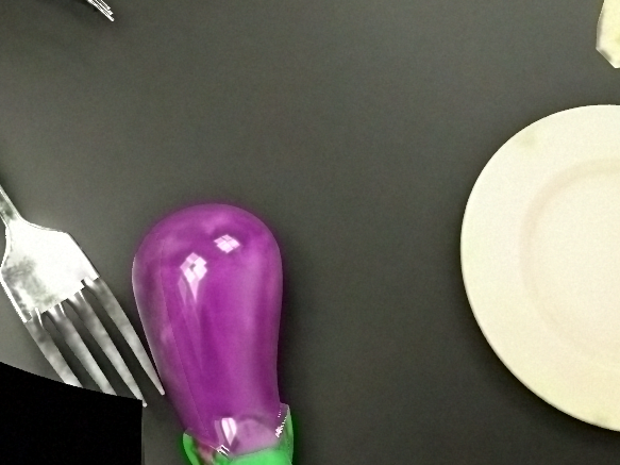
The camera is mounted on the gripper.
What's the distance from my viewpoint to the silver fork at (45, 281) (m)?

0.275 m

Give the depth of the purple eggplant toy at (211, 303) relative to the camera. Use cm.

24.3 cm

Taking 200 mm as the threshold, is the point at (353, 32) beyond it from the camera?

yep

